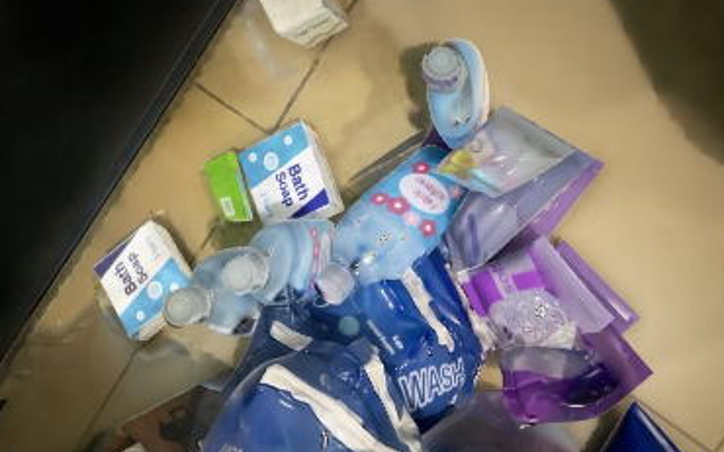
### At what distance from the camera does the dark blue bag at (276, 411) appear?
A: 0.396 m B: 0.669 m
A

### I'd like the distance from the camera to the spot at pixel (568, 312).
A: 4.448 m B: 0.984 m C: 2.092 m D: 0.463 m
D

### Of the two, the white block at (296, 16) and the spot at pixel (558, 323), which one is farther back?
A: the white block at (296, 16) B: the spot at pixel (558, 323)
A

### What is the range offset of the spot at pixel (325, 180) behind the spot at pixel (572, 278)?
A: 0.152 m B: 0.100 m
B

### Please tell me the depth of the purple bag at (552, 378) as seen from the camera.
A: 0.218 m B: 0.455 m C: 0.315 m D: 0.151 m
B

### From the white block at (296, 16), how far is the purple bag at (552, 378)?
A: 1.855 m B: 0.399 m C: 0.861 m D: 0.185 m
B

### What depth does the camera see the spot at pixel (439, 169) at?
A: 1.728 m B: 1.119 m C: 0.469 m D: 0.725 m
C

